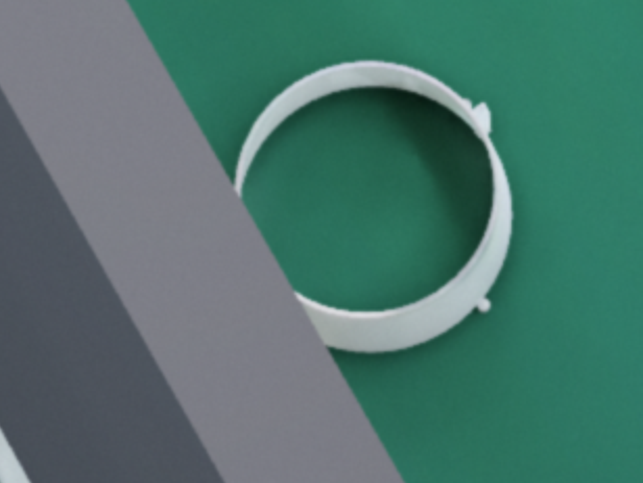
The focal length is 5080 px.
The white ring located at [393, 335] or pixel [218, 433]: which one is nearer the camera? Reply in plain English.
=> Pixel [218, 433] is closer.
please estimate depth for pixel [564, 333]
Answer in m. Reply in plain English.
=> 2.29 m or so.
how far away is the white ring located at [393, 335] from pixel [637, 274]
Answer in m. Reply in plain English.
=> My estimate is 0.12 m.
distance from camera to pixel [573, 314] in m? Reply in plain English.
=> The camera is 2.29 m from pixel [573, 314].
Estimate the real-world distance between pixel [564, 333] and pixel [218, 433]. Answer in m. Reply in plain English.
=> Estimated: 1.31 m.
